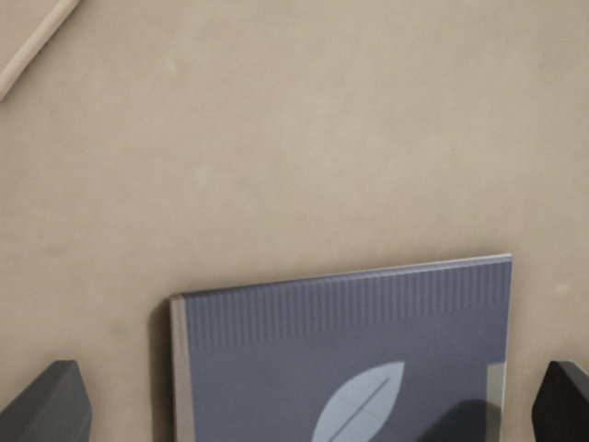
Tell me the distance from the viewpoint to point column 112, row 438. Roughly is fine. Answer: 0.11 metres
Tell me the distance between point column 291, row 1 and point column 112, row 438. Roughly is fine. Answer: 0.08 metres
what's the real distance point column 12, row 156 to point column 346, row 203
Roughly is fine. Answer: 0.05 metres
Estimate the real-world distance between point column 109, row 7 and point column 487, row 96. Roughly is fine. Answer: 0.06 metres
